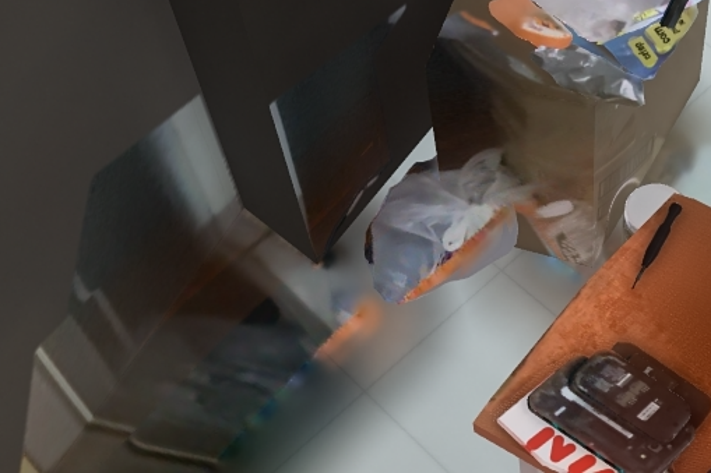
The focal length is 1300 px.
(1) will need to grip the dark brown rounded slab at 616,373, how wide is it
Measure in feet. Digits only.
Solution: 0.2
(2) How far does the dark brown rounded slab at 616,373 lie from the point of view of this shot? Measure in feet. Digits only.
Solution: 4.2
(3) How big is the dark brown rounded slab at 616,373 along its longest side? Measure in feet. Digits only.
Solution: 0.4
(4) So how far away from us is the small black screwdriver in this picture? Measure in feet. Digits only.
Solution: 4.5
